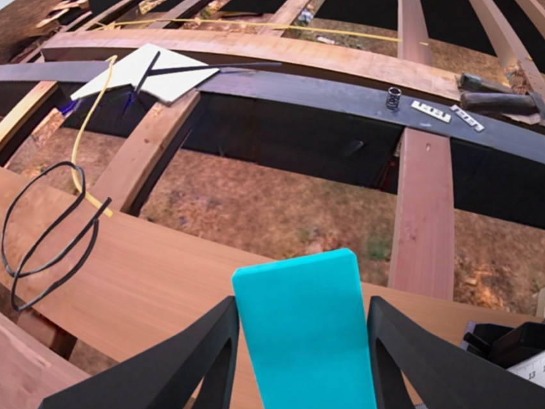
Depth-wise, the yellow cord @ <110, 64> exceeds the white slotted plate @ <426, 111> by fourteen centimetres.
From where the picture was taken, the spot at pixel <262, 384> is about eleven centimetres away.
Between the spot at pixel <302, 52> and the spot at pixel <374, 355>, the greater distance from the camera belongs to the spot at pixel <302, 52>.
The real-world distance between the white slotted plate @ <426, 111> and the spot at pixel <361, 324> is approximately fifty-nine centimetres.
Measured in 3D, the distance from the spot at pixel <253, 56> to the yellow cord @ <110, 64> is thirty-eight centimetres.
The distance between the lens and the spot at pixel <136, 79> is sixty-nine centimetres.
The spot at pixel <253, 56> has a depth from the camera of eighty-two centimetres.
